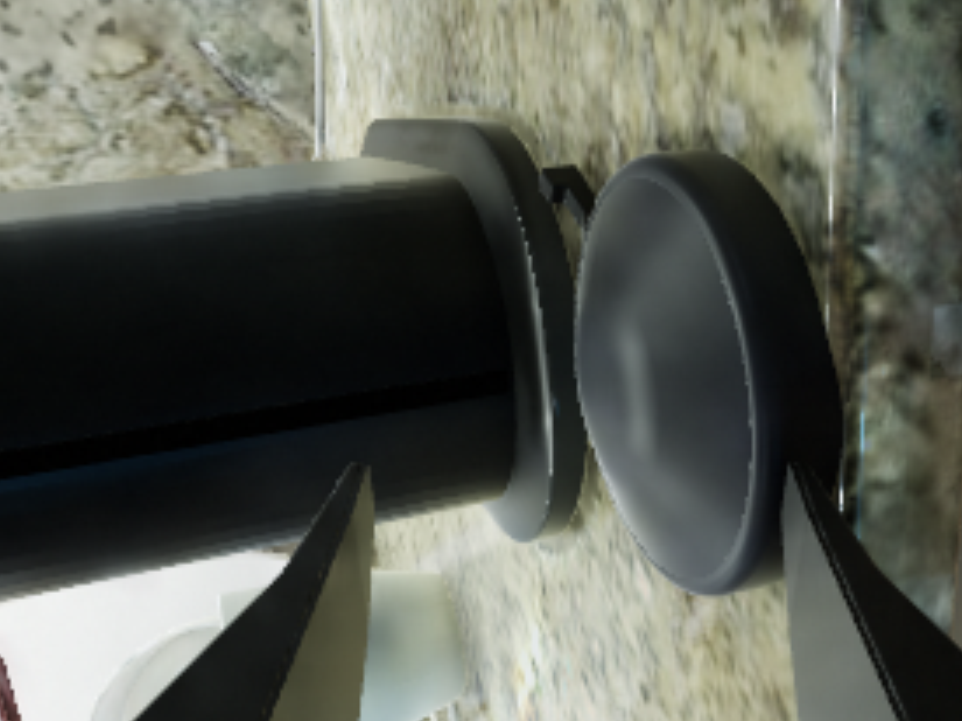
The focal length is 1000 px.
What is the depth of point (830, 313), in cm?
16.4
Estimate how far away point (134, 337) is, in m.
0.249
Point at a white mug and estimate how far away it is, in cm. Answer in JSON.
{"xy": [400, 617], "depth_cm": 50.1}
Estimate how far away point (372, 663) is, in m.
0.488
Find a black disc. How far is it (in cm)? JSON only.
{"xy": [704, 400], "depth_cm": 17.3}
